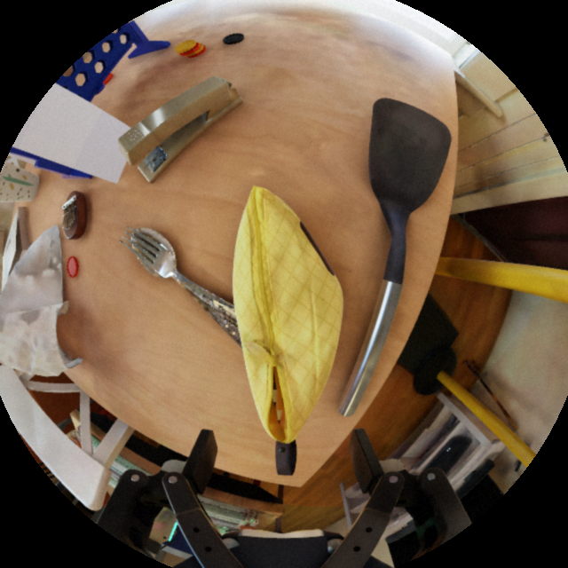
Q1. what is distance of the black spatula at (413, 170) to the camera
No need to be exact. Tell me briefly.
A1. From the lens, the black spatula at (413, 170) is about 0.16 m away.

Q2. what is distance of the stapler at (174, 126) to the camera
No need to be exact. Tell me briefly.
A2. From the lens, the stapler at (174, 126) is about 0.14 m away.

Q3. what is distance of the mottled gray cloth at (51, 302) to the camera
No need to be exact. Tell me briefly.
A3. From the lens, the mottled gray cloth at (51, 302) is about 0.18 m away.

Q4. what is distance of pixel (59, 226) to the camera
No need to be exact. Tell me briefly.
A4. From the lens, pixel (59, 226) is about 0.19 m away.

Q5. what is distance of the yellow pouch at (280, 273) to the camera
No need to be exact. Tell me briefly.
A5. From the lens, the yellow pouch at (280, 273) is about 0.14 m away.

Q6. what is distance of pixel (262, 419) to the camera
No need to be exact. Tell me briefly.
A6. From the lens, pixel (262, 419) is about 0.14 m away.

